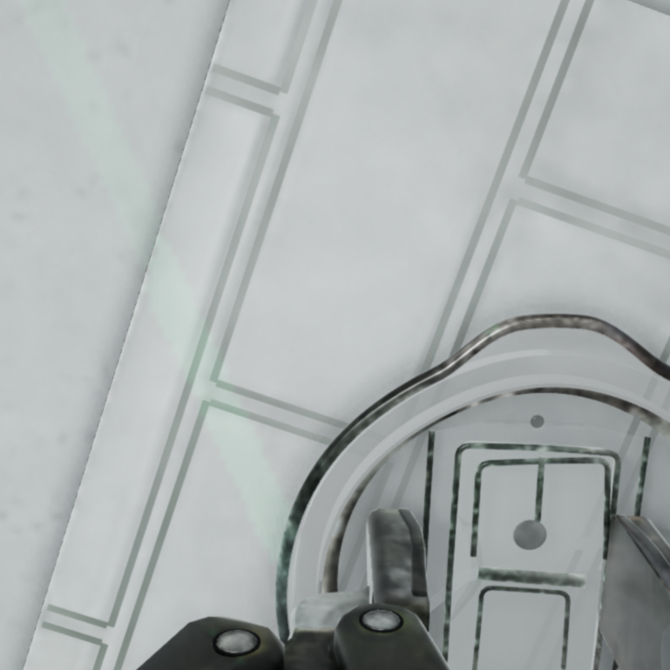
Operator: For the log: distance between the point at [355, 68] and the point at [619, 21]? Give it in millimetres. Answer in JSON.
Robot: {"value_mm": 42}
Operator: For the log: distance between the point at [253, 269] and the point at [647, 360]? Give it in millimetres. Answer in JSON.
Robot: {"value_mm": 65}
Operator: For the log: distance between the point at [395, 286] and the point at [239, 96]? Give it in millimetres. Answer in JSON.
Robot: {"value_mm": 40}
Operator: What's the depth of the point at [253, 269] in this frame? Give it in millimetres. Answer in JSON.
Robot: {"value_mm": 161}
